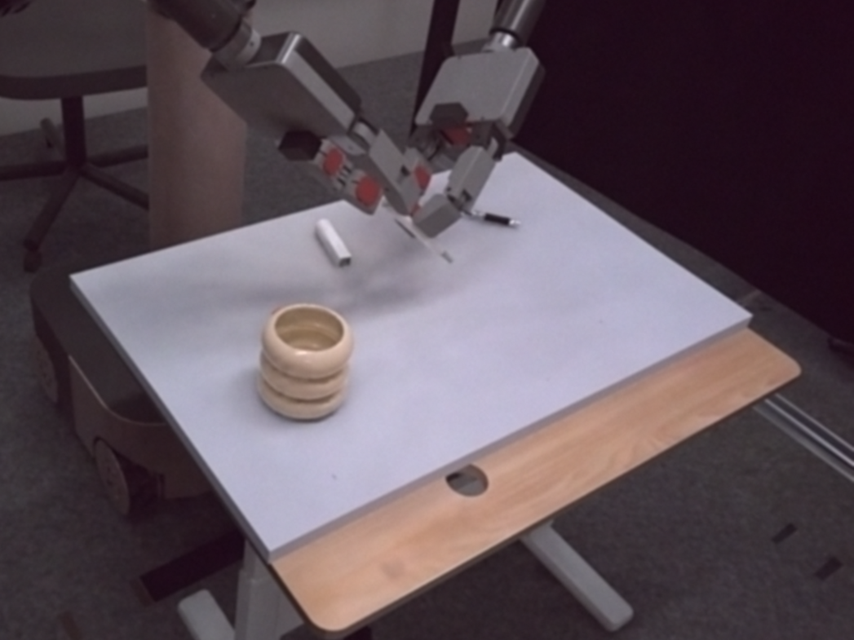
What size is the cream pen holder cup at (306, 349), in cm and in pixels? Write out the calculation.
True span ≈ 13.1 cm
Opposite edges: (301, 418), (310, 305)
Apparent span = √((310 - 301)² + (418 - 305)²) = 113 px
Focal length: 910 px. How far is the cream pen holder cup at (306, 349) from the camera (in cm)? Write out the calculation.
Depth = focal length · true span / apparent span = 910 · 13.1 / 113 = 105.5 cm
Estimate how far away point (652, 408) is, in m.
1.145
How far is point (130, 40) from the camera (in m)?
2.108
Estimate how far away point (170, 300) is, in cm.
117.1
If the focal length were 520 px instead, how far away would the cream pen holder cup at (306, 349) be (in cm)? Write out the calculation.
Depth = focal length · true span / apparent span = 520 · 13.1 / 113 = 60.3 cm
